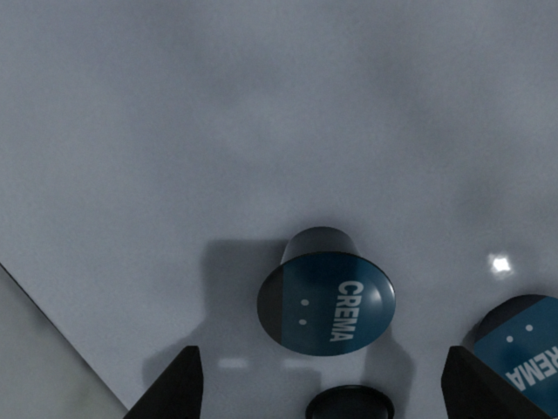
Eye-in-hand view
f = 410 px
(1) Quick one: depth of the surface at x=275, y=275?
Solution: Approximately 108 mm
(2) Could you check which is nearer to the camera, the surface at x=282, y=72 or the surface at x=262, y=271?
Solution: The surface at x=282, y=72
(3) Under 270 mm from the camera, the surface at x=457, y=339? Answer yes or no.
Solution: Yes
